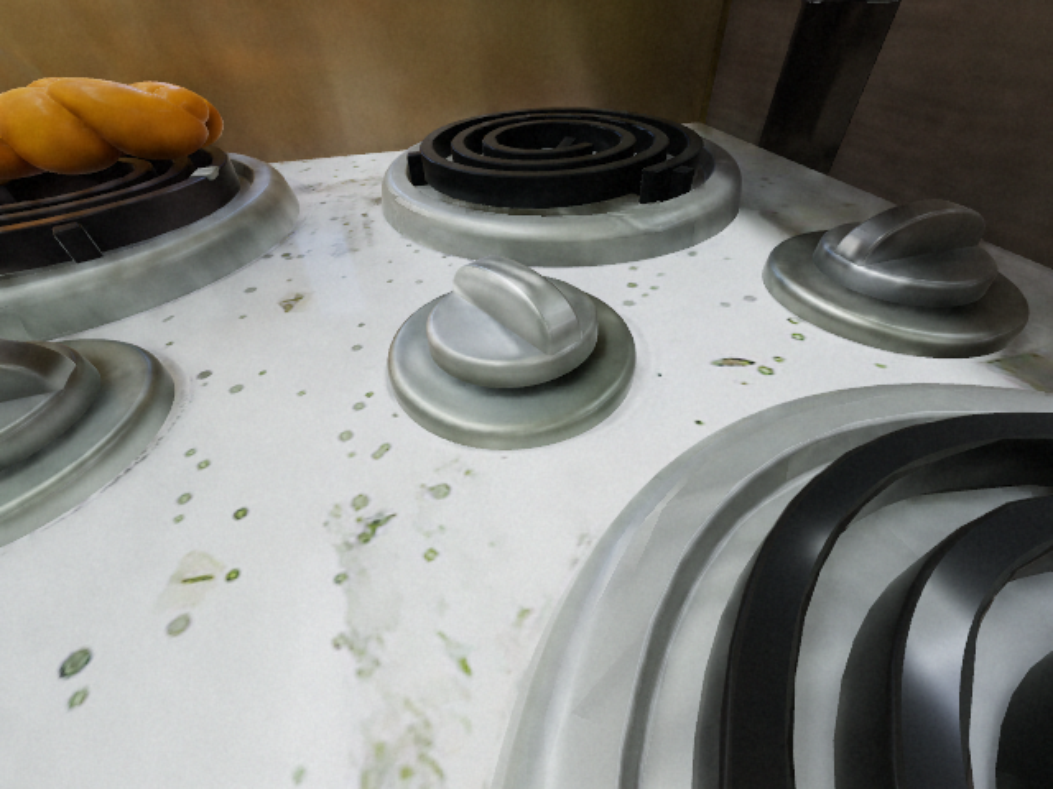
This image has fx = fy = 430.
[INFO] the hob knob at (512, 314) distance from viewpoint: 8 centimeters
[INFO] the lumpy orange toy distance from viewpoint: 12 centimeters
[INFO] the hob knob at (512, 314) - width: 2 centimeters
